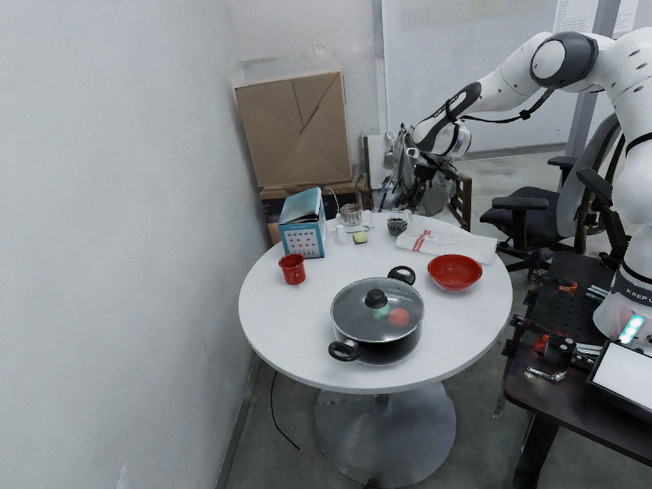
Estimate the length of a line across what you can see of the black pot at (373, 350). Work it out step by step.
Actual size ≈ 22.7 cm
Edge pixels: (331, 343), (419, 342)
Size in pixels = √((419 - 331)² + (343 - 342)²) = 88 px
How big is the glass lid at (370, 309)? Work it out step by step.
Actual size ≈ 24.6 cm
Edge pixels: (330, 309), (425, 309)
Size in pixels = 425 - 330 = 95 px
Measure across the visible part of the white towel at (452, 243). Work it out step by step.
Actual size ≈ 33.5 cm
Edge pixels: (399, 235), (494, 251)
Size in pixels = √((494 - 399)² + (251 - 235)²) = 96 px
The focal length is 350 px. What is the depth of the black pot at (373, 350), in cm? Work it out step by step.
Depth = focal length · actual size / size in pixels = 350 · 22.7 / 88 = 90.3 cm
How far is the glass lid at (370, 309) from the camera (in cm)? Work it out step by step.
Depth = focal length · actual size / size in pixels = 350 · 24.6 / 95 = 90.6 cm
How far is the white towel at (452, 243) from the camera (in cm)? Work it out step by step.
Depth = focal length · actual size / size in pixels = 350 · 33.5 / 96 = 122.1 cm
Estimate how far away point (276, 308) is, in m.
1.154
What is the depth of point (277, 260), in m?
1.397
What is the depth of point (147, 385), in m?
1.032
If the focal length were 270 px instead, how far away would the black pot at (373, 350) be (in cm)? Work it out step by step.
Depth = focal length · actual size / size in pixels = 270 · 22.7 / 88 = 69.6 cm
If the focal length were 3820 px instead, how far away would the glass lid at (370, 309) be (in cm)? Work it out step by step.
Depth = focal length · actual size / size in pixels = 3820 · 24.6 / 95 = 989.2 cm
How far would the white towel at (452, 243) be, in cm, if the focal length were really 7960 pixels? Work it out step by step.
Depth = focal length · actual size / size in pixels = 7960 · 33.5 / 96 = 2777.7 cm
